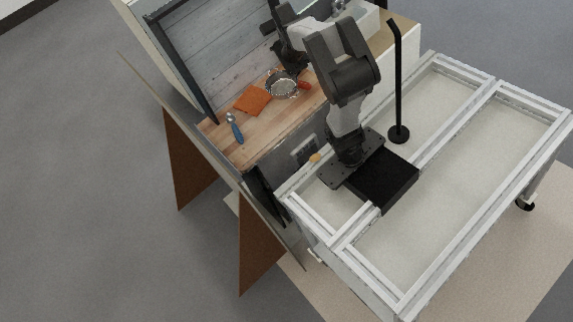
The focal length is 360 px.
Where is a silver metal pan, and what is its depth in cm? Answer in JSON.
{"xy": [274, 82], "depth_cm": 109.3}
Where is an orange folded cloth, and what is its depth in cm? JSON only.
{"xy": [250, 96], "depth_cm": 116.1}
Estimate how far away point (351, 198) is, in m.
0.942
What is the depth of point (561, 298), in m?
1.093
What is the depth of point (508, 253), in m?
1.198
